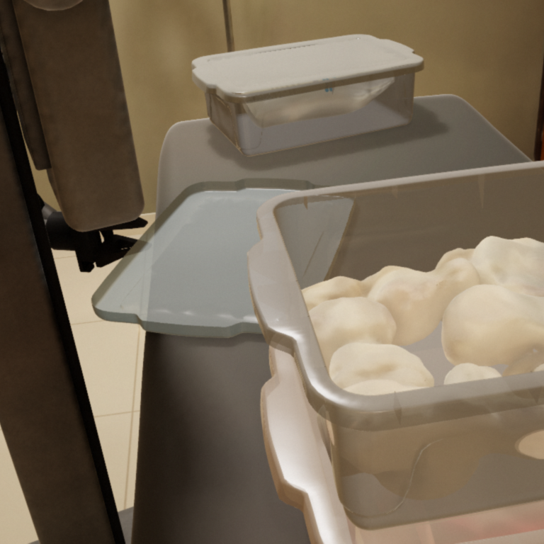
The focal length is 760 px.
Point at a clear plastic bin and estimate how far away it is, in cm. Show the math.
Location: (281, 121)
Edge pixels: (214, 125), (412, 106)
Span in the image = √((412 - 214)² + (125 - 106)²) = 199 px
Actual span ≈ 37.6 cm
Depth = focal length × actual span / span in the image = 760 × 37.6 / 199 = 143.6 cm
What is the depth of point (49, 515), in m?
1.064
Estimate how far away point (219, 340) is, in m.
0.866
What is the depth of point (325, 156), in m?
1.339
